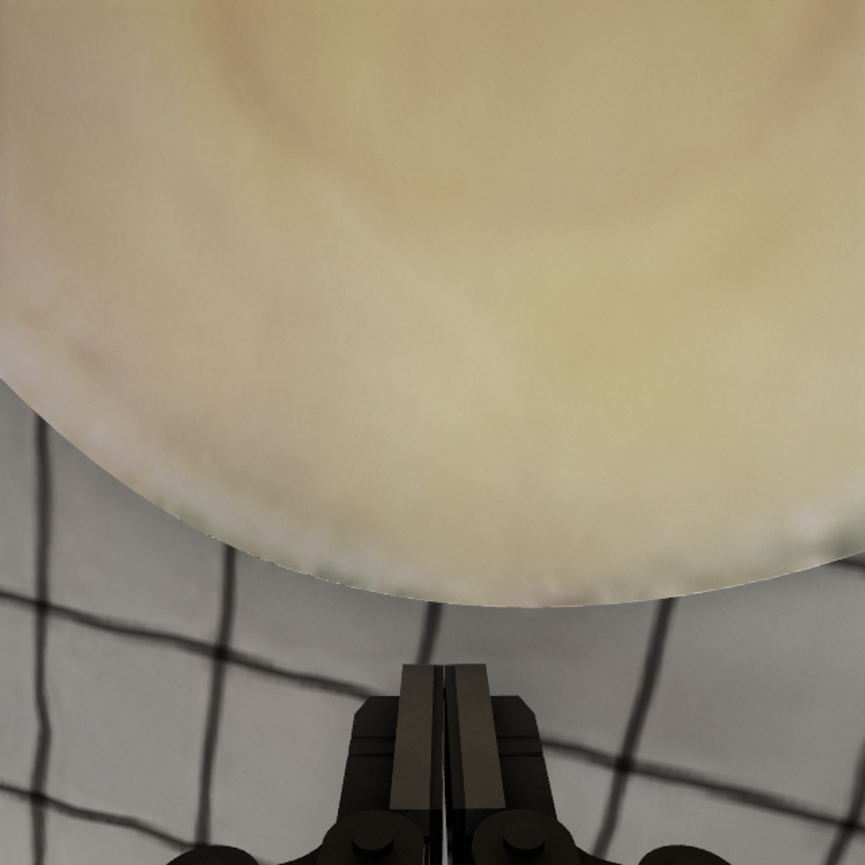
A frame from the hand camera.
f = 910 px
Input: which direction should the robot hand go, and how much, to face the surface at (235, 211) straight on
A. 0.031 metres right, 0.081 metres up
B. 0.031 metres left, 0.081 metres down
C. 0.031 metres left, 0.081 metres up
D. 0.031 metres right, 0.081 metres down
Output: C
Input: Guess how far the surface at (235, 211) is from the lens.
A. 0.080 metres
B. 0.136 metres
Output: B
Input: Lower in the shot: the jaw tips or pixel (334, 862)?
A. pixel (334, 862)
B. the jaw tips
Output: A
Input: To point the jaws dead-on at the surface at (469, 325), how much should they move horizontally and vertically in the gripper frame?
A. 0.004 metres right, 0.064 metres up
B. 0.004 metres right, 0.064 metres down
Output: A
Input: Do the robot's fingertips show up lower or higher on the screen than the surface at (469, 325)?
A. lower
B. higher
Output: A
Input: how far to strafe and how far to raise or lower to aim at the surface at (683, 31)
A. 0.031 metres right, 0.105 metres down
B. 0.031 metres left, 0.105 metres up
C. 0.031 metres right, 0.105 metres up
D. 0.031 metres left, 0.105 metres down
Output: C
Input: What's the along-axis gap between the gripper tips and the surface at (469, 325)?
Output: 0.011 metres
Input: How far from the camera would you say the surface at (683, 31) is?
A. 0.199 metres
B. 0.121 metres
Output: B
